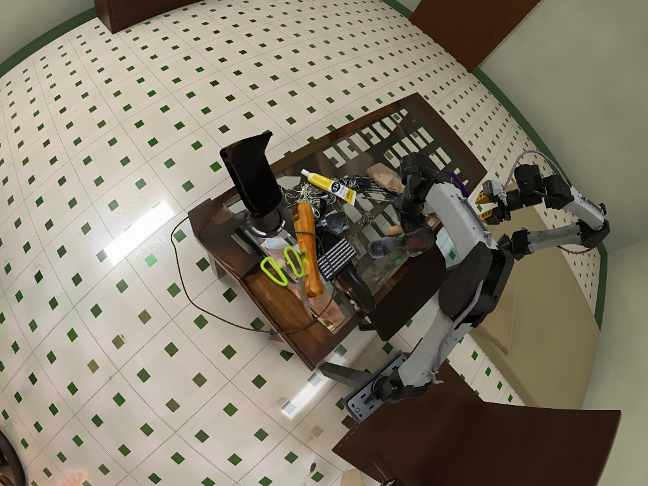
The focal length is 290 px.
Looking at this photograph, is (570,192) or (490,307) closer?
(490,307)

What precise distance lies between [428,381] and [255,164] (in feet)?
1.86

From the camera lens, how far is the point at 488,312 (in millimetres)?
424

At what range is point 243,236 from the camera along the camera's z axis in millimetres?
655

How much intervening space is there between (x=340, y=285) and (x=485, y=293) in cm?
35.8

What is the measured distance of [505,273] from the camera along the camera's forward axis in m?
0.40

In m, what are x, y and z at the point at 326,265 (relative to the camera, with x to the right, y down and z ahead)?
(0.007, 0.055, 0.694)

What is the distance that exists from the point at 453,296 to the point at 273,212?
46.7 centimetres

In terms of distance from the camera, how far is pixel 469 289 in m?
0.39

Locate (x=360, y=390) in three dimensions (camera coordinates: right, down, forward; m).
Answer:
(0.090, 0.362, 0.637)

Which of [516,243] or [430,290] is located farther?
[430,290]

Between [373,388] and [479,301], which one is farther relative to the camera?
[373,388]

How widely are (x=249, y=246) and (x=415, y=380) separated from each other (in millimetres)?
472

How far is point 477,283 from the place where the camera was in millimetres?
387

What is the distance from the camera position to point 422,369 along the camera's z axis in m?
0.49

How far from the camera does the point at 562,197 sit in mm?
549

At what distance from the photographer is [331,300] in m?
0.67
